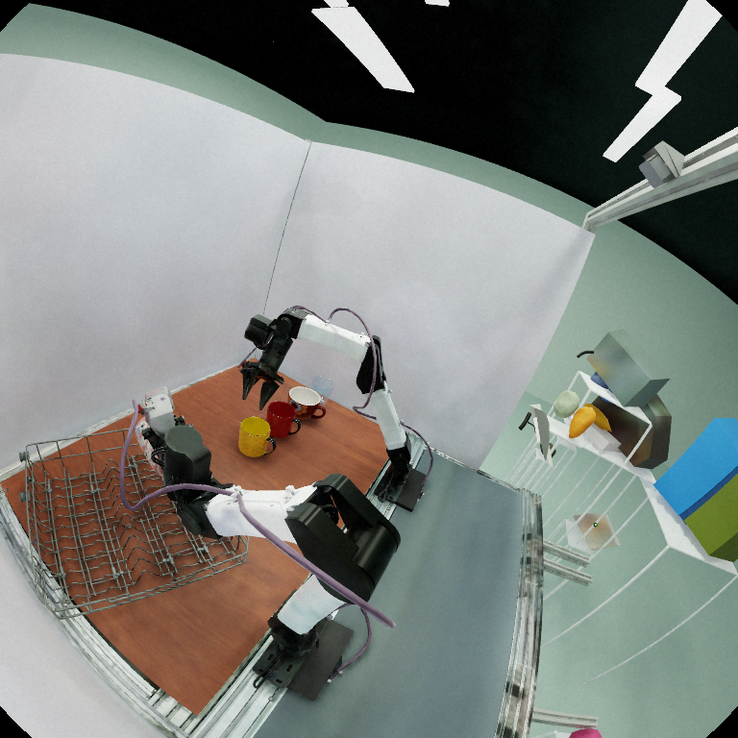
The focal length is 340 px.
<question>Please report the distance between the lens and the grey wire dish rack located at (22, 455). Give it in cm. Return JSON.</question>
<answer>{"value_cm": 47.8}</answer>
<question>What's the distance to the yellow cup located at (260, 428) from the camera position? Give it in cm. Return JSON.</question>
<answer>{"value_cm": 97.1}</answer>
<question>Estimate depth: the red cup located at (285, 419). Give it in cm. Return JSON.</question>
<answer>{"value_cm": 100.2}</answer>
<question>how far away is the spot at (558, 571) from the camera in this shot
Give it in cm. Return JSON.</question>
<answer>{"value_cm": 85.5}</answer>
